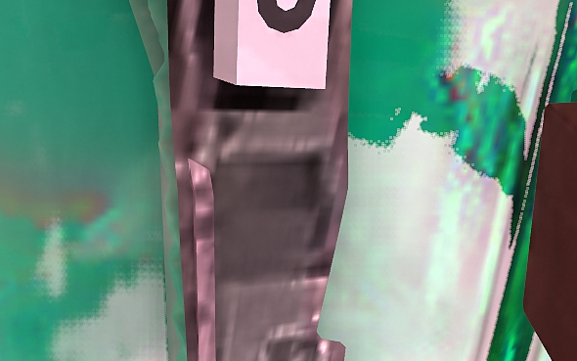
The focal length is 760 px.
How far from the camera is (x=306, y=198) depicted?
9.4 cm

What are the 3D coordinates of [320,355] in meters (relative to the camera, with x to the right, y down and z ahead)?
(0.004, 0.025, 0.107)

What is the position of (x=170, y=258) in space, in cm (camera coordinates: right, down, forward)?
(-1.5, 1.0, 9.9)

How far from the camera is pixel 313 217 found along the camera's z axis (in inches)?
3.78

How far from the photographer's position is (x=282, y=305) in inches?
3.93

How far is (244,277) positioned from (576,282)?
43 millimetres

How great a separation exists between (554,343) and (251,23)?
0.042 m

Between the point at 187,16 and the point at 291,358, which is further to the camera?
the point at 291,358

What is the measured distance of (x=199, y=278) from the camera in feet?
0.298

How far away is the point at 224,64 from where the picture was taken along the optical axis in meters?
0.074

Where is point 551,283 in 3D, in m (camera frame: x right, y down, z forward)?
(0.025, 0.010, 0.071)

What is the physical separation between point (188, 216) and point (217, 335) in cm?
1.8

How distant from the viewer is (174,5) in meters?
0.074

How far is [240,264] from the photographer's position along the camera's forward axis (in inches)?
3.71

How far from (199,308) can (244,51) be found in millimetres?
35

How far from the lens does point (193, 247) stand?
0.090 metres

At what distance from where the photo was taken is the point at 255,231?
0.093m

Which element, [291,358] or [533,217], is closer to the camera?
[533,217]

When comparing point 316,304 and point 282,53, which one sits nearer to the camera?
point 282,53

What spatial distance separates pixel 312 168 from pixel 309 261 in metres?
0.014
